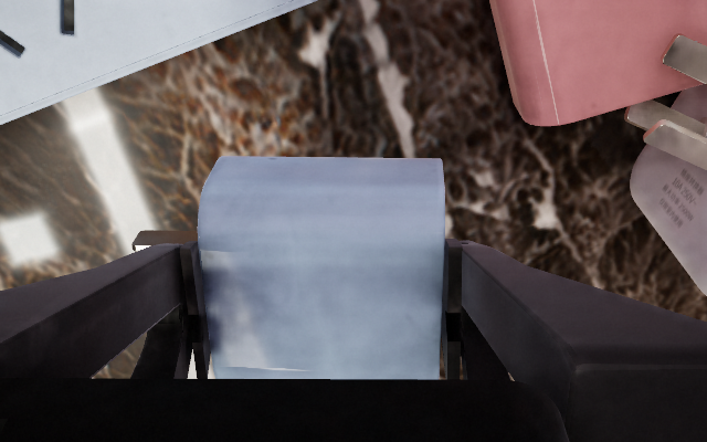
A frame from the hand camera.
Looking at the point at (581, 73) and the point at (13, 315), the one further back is the point at (581, 73).
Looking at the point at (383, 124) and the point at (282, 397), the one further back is the point at (383, 124).
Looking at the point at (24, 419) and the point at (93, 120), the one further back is the point at (93, 120).
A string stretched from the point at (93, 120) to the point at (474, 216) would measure 4 inches.
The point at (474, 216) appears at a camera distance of 8 inches.
